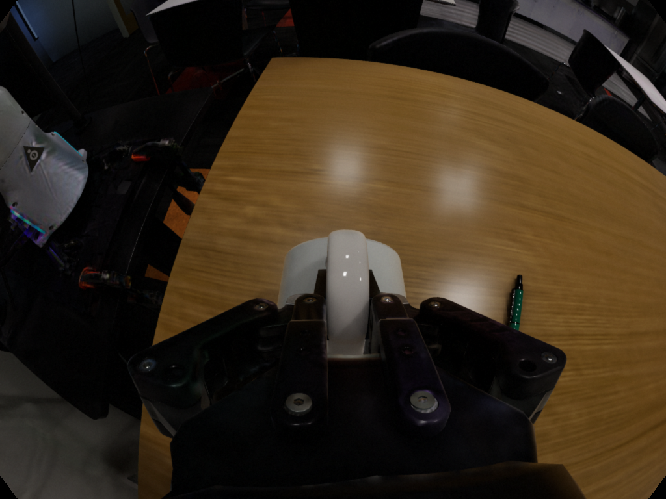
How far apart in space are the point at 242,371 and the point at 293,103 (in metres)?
0.372

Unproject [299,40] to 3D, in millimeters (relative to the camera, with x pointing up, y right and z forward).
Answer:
(739, -118, 782)

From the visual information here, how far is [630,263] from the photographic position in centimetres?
25.9

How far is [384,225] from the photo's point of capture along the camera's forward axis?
0.923ft

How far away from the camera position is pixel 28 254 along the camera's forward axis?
11.72 inches

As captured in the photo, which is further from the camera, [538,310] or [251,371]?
[538,310]

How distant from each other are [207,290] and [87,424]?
877 millimetres

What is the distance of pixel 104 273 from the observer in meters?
0.249

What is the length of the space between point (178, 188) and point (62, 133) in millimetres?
821

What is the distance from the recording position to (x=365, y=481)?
1.9 centimetres

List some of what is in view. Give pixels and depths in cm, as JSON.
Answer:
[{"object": "chair", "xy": [205, 45], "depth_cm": 87.0}, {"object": "green pen", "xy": [513, 316], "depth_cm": 23.2}]

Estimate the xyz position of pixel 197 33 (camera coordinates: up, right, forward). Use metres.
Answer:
(0.887, -0.556, 0.797)

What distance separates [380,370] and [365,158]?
288 millimetres

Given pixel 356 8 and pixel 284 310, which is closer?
pixel 284 310

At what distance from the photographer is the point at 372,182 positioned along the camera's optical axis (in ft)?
0.993

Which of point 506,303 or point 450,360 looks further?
point 506,303

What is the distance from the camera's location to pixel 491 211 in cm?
28.9

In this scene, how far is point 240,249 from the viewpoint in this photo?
272mm
